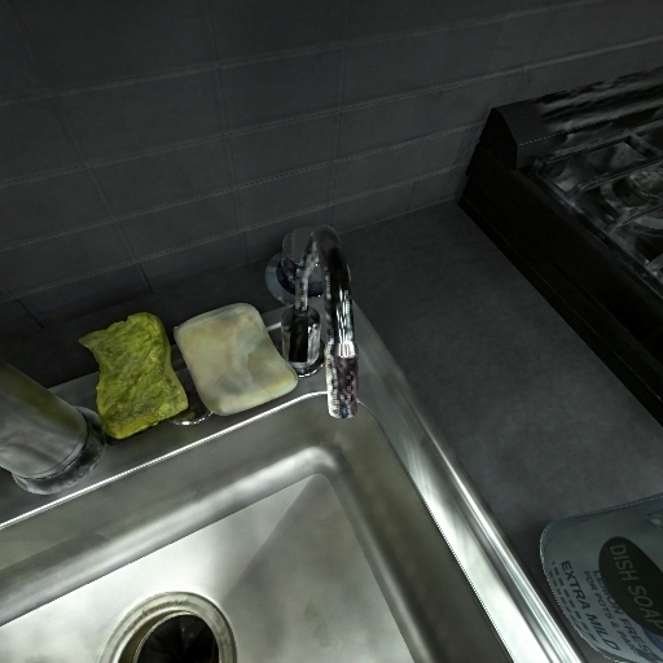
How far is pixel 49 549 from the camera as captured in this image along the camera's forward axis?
1.191 ft

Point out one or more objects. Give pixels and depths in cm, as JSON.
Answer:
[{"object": "yellow sponge", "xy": [141, 350], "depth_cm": 34.2}, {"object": "cream rounded block", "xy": [242, 365], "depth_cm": 32.5}, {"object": "thin tap", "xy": [339, 297], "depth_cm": 12.6}]

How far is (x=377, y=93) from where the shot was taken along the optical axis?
0.339 m

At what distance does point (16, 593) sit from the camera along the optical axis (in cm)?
36.4

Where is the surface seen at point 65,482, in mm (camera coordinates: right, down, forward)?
(-191, 108, 296)

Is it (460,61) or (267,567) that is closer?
(460,61)

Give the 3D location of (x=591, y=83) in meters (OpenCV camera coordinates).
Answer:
(0.286, -0.273, 0.454)

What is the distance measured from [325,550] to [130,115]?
0.400 m

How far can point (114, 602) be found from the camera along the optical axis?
374 mm

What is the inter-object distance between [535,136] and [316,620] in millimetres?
504

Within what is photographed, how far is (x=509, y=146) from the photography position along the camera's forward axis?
0.407 m

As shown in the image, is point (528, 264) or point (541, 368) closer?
point (541, 368)

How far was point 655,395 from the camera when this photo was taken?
368 millimetres

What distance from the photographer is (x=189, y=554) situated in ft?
1.300

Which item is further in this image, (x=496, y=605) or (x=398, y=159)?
(x=398, y=159)

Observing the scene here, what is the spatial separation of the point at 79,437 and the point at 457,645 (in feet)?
1.139

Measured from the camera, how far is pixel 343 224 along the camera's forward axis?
45.0 cm

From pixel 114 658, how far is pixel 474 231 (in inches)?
21.58
